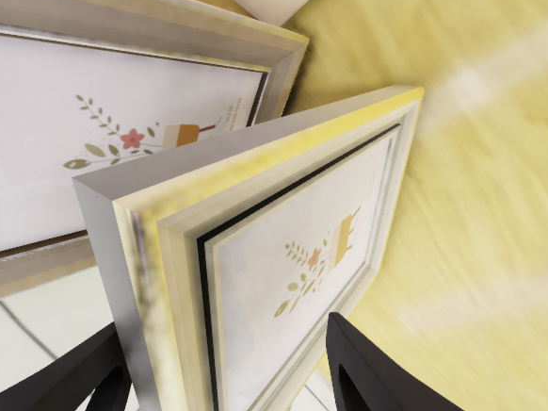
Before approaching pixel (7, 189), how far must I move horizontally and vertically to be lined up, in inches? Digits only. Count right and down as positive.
(-3.7, -1.3)

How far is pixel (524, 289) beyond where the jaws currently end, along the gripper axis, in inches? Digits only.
3.9

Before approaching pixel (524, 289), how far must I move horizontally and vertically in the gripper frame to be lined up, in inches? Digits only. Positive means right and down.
(+8.0, +2.6)

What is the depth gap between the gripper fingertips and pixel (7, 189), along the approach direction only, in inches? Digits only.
1.6

